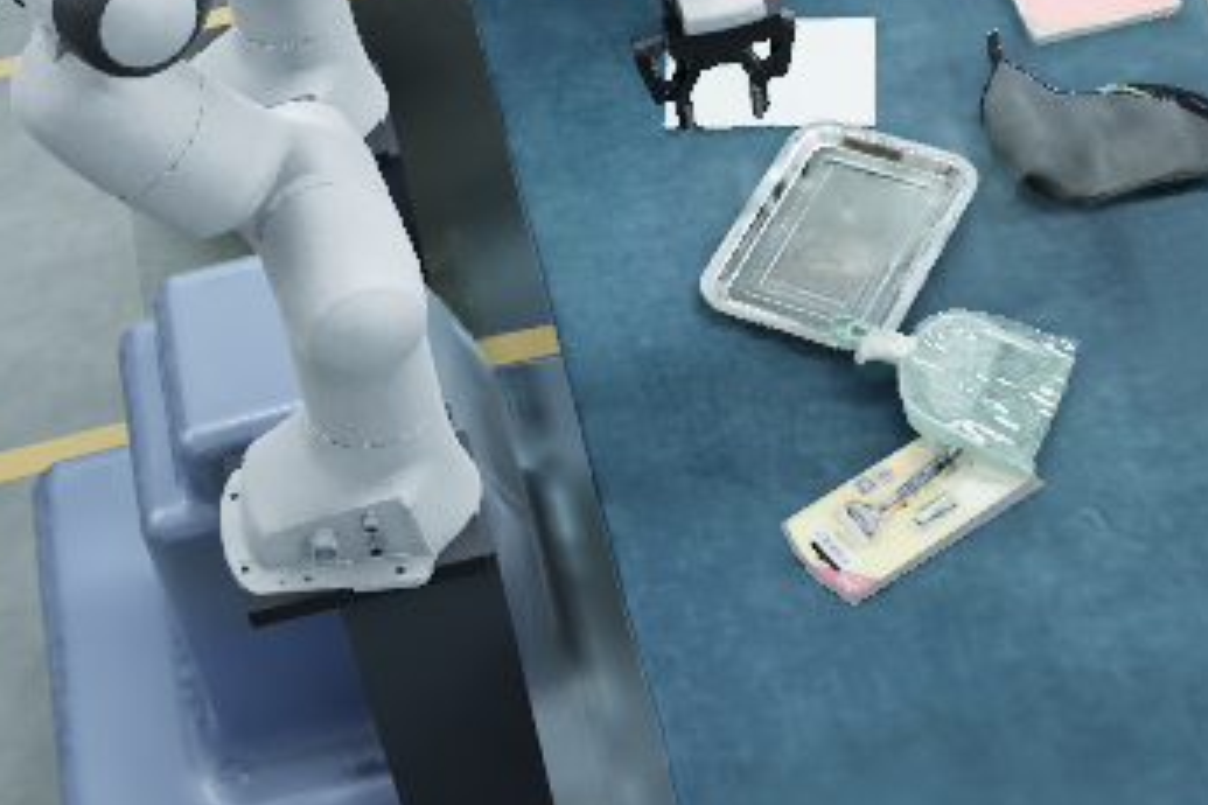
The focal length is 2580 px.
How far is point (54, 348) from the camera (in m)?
3.421
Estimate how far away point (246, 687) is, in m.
2.485
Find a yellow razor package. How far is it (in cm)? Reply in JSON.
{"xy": [901, 495], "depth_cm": 216.1}
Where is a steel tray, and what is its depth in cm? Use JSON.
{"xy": [831, 176], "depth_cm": 244.6}
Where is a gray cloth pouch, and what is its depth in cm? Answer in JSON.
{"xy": [1073, 127], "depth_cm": 242.0}
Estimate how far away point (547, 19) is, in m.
2.647
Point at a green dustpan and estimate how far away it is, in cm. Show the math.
Location: (1020, 372)
Edge pixels: (830, 332), (1056, 408)
Size in the image = √((1056 - 830)² + (408 - 332)²) = 238 px
Actual size ≈ 20.4 cm
Depth = focal length · actual size / size in the image = 2580 · 20.4 / 238 = 221.1 cm
